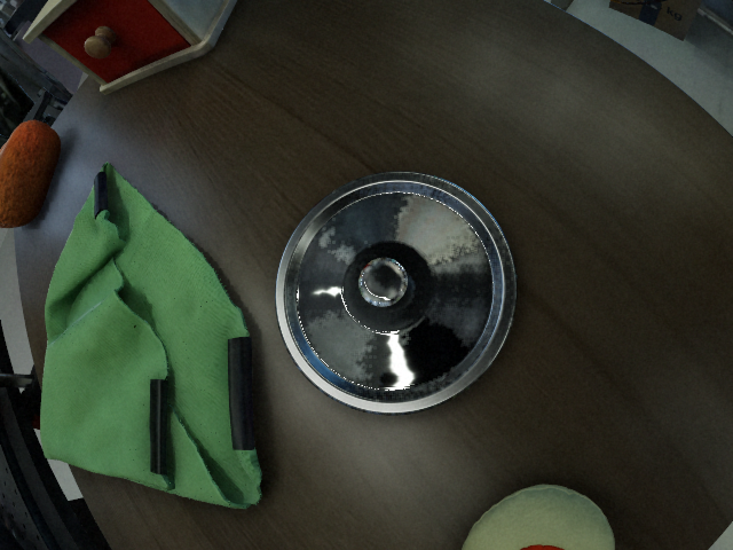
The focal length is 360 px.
the silver pot lid near (388, 265) z-depth: 13 cm.
deeper object, the green cloth near (110, 312) vs the spot at pixel (614, 474): The green cloth near (110, 312).
distance camera to the spot at pixel (255, 171): 17 cm.
the spot at pixel (317, 411)–the green cloth near (110, 312) distance: 12 cm.
straight-line distance the spot at pixel (614, 474) to the silver pot lid near (388, 265): 12 cm.
the spot at pixel (203, 284) distance from viewpoint: 16 cm.
